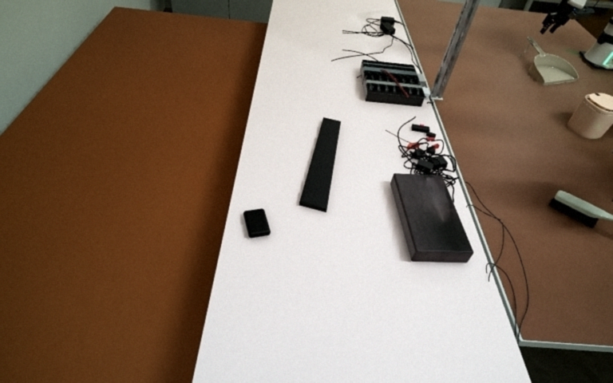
1. Which is farther out, the dustpan near (x=555, y=69) or the small black block near (x=261, y=223)?
The dustpan.
2. Would you say the white brush near (x=563, y=199) is behind the small bin near (x=595, y=119), depth-wise, from the camera's view?
Nope.
3. How much distance separates the camera from the spot at (x=132, y=301) (feet)? Round it.
3ft.
4. How far does the spot at (x=381, y=69) lie from the point of view of this shot (feet)? Round it.
6ft.
5. What's the z-distance of the dark rectangular box near (x=424, y=214) from the camera (feet)? Round it.
4ft.
6. Depth estimate for the spot at (x=183, y=209), please. Give it in feet. Round it.
4ft.
7. How far do you reckon the black bar near (x=322, y=156) is from the small bin near (x=595, y=119) (feet)? Round it.
4ft.
